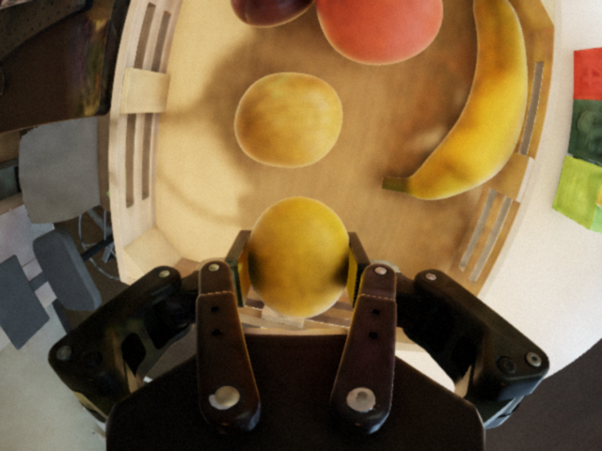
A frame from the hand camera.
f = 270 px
(1) How far would my fingertips travel in a straight line to get to the yellow banana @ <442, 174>?
Solution: Around 10.0 cm to the yellow banana.
(2) How should the TCP move, along its own three axes, to reach the green block @ <579, 179>?
Solution: 24.7 cm right, 5.1 cm up and 1.5 cm forward to reach the green block @ <579, 179>.
